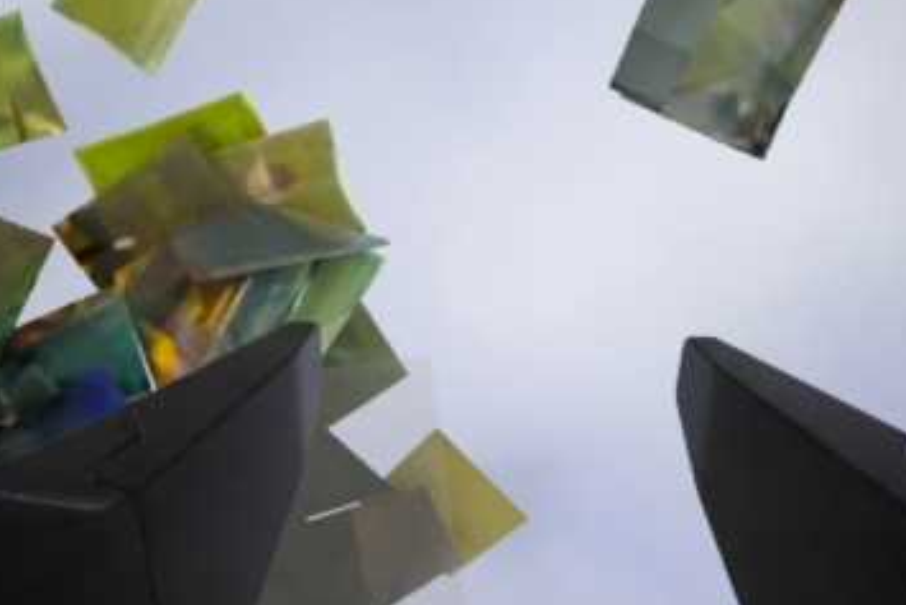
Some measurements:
Input: How far are you from the spot at x=80, y=26? Measure from the fingertips. (Unit: centimetres)
Output: 12.5 cm
